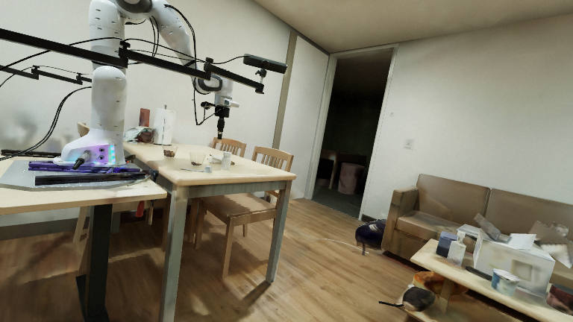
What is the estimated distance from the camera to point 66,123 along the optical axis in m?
1.629

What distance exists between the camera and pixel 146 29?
185.5cm

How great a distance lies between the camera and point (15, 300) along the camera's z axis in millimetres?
1098

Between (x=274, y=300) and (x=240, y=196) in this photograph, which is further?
(x=240, y=196)

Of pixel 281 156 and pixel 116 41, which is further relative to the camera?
pixel 281 156

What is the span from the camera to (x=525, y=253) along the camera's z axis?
1150mm

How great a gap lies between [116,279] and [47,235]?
82.7 centimetres

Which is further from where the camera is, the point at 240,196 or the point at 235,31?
the point at 235,31

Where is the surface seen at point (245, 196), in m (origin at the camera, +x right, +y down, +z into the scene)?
(-0.356, 0.305, 1.920)

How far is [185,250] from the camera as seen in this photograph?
1.756 metres

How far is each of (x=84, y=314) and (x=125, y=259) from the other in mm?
588

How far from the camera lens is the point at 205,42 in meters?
2.208

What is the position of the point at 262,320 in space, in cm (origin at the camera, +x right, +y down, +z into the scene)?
(-12.9, 87.2, 122.2)

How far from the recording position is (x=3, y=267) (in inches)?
50.88

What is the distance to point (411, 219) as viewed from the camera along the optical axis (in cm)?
209.9

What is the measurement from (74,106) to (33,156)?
36.37 inches

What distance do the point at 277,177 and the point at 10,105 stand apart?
1777 mm
